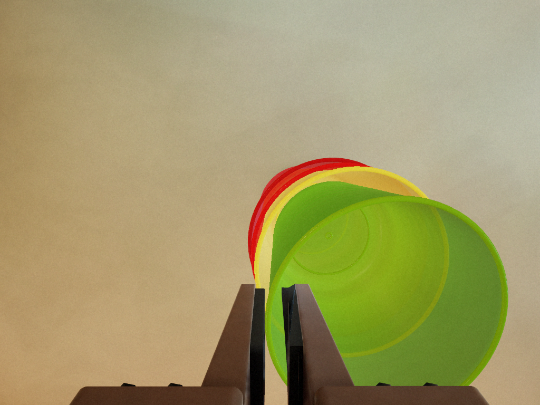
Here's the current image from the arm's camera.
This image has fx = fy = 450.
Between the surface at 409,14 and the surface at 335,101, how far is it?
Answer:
Estimated: 2.7 inches.
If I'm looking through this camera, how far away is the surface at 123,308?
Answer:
Its depth is about 11.1 inches.
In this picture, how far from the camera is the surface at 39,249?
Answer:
It's about 10.7 inches away.
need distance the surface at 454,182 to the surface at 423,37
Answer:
approx 3.6 inches
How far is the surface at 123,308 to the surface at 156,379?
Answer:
I get 2.1 inches.
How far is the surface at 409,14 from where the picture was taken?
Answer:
10.5 inches or so.
